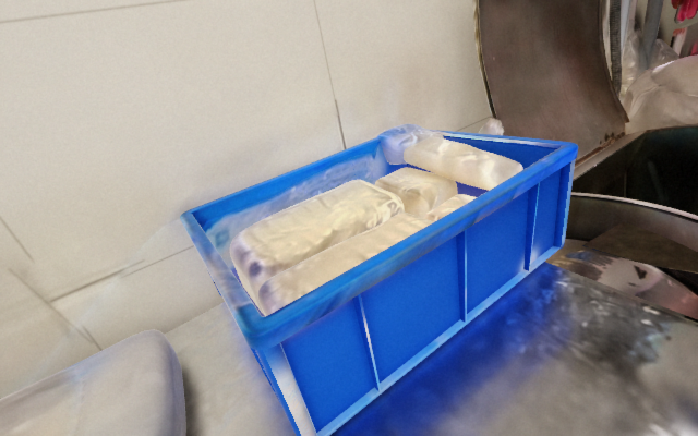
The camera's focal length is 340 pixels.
(1) is the spot at pixel (x=545, y=171) further away than 5.7 inches from cam
Write 1 for yes and 0 for no.
Solution: 1
(2) Check whether the spot at pixel (x=626, y=98) lies at a greater depth than the blue plastic crate at (x=464, y=253). Write 1 for yes and 0 for no.
Solution: 1
(3) Which would the camera see as farther away: the spot at pixel (x=553, y=232) or the spot at pixel (x=601, y=183)?
Solution: Farther: the spot at pixel (x=601, y=183)
(4) What's the depth of the spot at pixel (x=530, y=271) in this frame? Use inches.
Solution: 16.5 inches.
